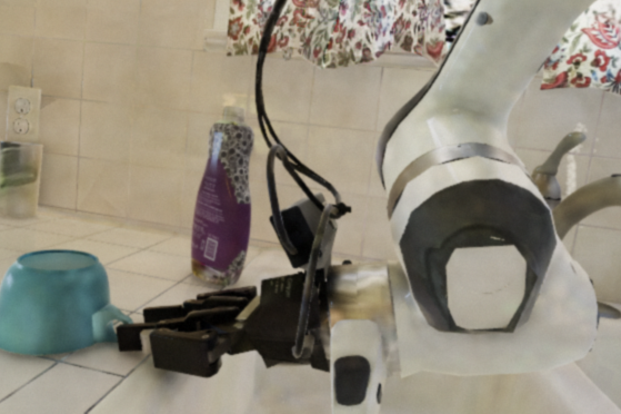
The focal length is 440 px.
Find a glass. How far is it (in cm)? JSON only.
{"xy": [12, 155], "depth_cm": 78.7}
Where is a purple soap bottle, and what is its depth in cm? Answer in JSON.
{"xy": [230, 199], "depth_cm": 55.0}
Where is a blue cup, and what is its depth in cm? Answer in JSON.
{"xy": [41, 286], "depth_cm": 35.0}
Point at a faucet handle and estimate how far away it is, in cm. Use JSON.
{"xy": [542, 183], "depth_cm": 63.1}
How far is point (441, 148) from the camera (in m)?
0.284
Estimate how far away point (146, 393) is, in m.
0.317
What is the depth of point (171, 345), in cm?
32.4
